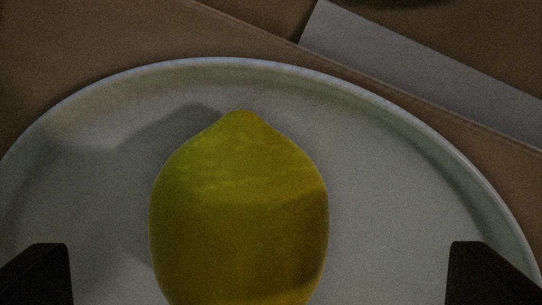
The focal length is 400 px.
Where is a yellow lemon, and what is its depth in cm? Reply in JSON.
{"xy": [226, 202], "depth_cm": 11.0}
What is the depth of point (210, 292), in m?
0.114
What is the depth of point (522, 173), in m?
0.158
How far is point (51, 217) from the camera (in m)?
0.189
